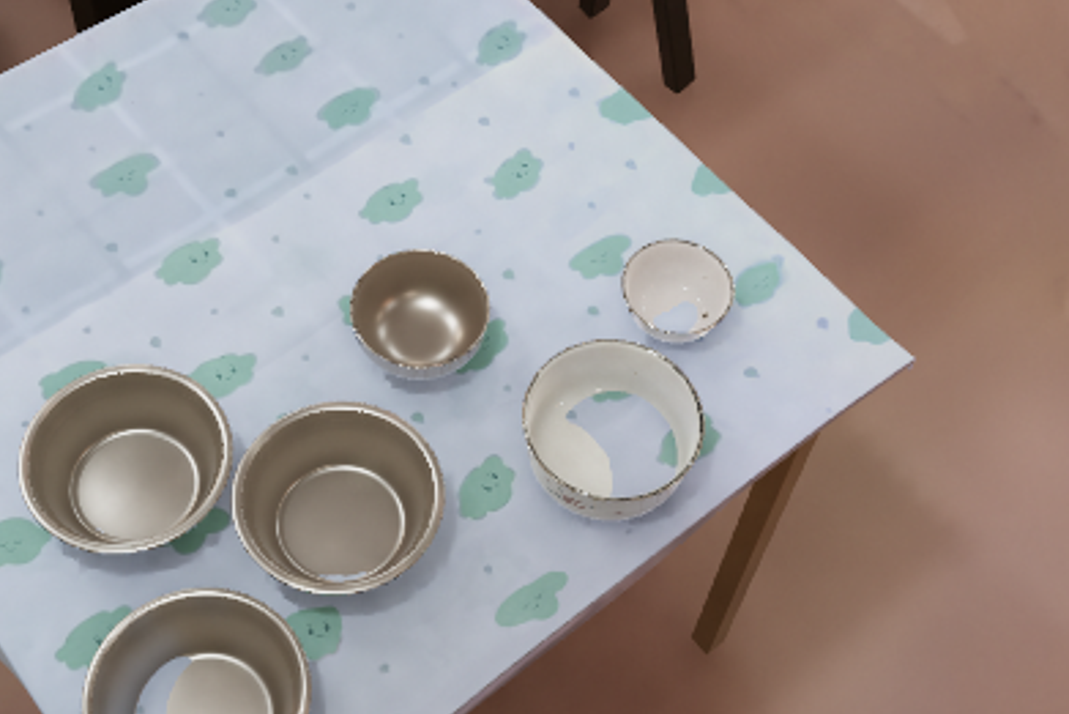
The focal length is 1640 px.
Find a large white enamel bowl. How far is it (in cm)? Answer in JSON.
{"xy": [556, 387], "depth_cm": 151.4}
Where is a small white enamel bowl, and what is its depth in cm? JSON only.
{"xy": [662, 266], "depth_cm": 159.7}
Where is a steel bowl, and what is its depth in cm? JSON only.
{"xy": [151, 477], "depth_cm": 145.9}
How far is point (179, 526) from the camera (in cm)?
137.2
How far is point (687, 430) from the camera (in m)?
1.493
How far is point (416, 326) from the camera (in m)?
1.556
